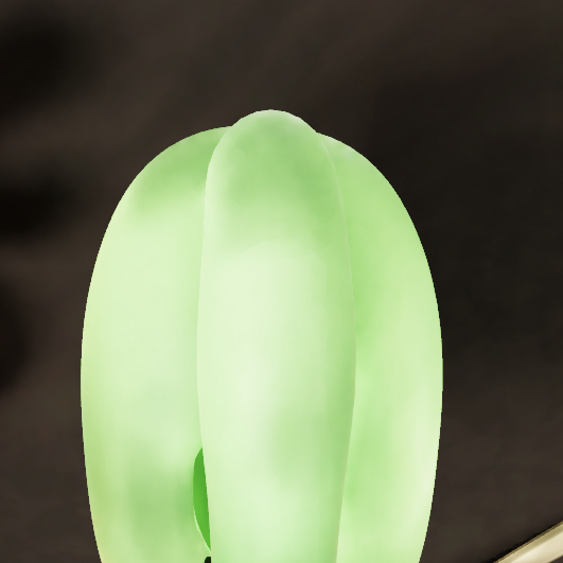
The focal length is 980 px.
From where the picture was taken, the light green lobed container at column 251, row 306 is about twelve centimetres away.
From where the picture was taken, pixel column 293, row 262 is about twelve centimetres away.
From where the picture was taken, pixel column 223, row 450 is about twelve centimetres away.
From where the picture was taken, pixel column 220, row 81 is about twenty-nine centimetres away.
From where the picture was taken, pixel column 394, row 485 is about seventeen centimetres away.
From where the picture was taken, pixel column 526, row 389 is about thirty-four centimetres away.
Measured point to point, pixel column 394, row 485 and the light green lobed container at column 251, row 306 are seven centimetres apart.
The segment joining pixel column 525, row 165 and pixel column 293, row 262 has a length of twenty centimetres.
